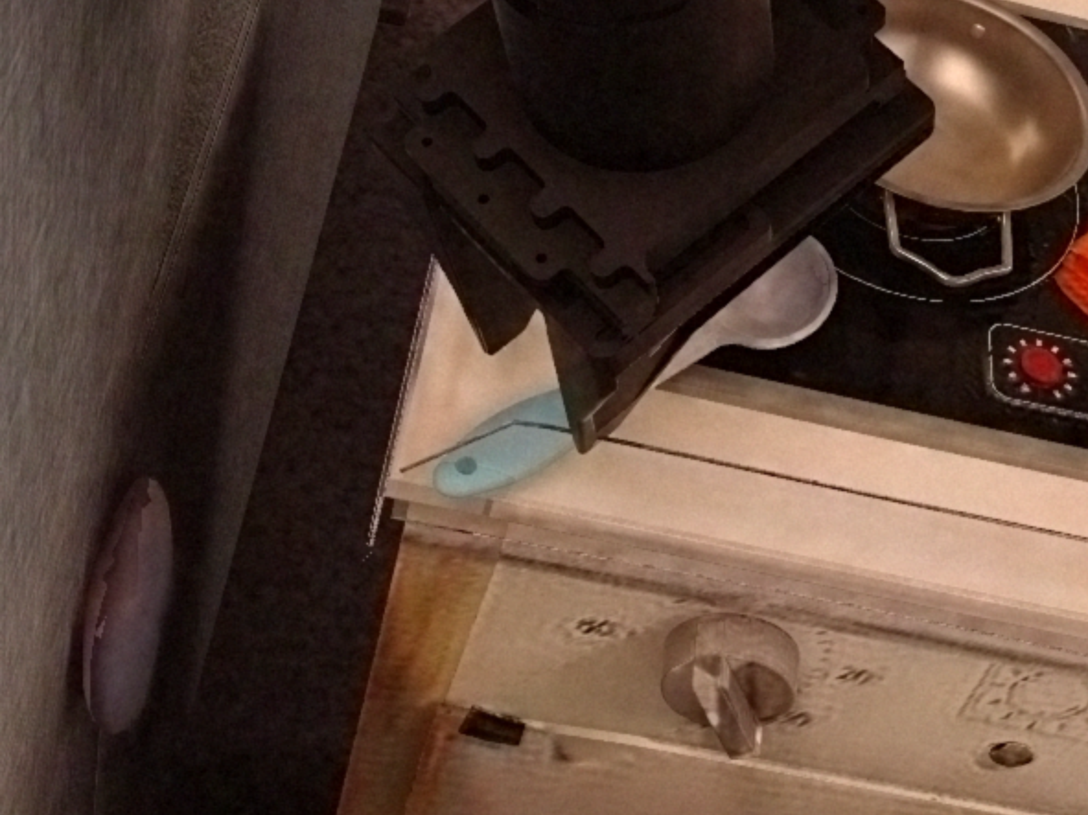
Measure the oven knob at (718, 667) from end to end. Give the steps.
Actual size ≈ 4.0 cm
Edges: (668, 632), (785, 714)
Apparent size = √((785 − 668)² + (714 − 632)²) = 143 px
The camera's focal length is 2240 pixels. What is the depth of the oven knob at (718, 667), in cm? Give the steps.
Depth = focal length × actual size / apparent size = 2240 × 4.0 / 143 = 62.7 cm
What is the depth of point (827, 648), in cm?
62.6
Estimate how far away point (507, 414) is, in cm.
57.5
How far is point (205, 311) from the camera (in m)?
0.818
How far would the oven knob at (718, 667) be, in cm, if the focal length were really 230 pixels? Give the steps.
Depth = focal length × actual size / apparent size = 230 × 4.0 / 143 = 6.4 cm
